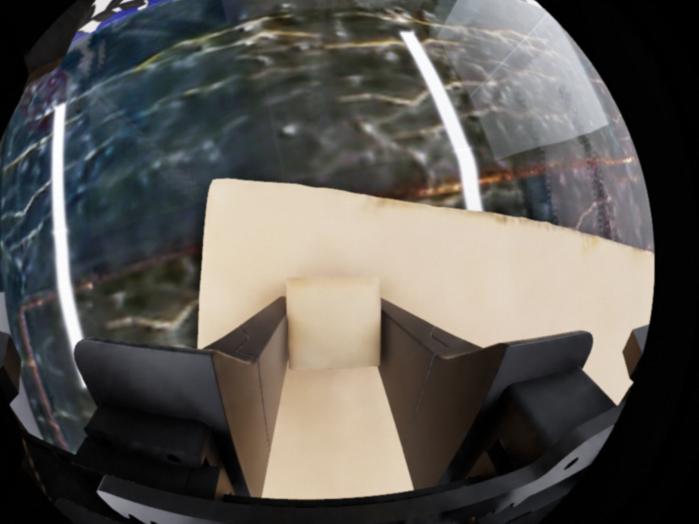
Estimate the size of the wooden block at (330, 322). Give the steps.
Actual size: about 3.0 cm
Edges: (287, 324), (380, 320)
Size in the image = sqrt((380 - 287)^2 + (324 - 320)^2) = 93 px
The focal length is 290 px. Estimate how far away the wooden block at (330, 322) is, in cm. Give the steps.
Distance = focal length * actual size / size in the image = 290 * 3.0 / 93 = 9.4 cm
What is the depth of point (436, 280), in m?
0.132
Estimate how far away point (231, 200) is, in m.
0.122
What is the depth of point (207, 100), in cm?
13.6
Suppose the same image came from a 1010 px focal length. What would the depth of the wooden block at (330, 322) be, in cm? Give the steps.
Distance = focal length * actual size / size in the image = 1010 * 3.0 / 93 = 32.6 cm
